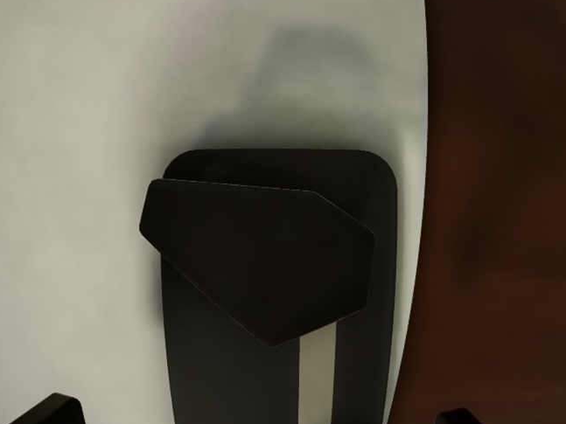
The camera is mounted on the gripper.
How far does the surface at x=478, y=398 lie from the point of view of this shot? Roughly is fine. Approx. 4 inches
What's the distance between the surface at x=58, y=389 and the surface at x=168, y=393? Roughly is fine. Approx. 2 inches
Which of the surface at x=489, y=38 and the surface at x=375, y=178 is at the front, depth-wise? The surface at x=375, y=178
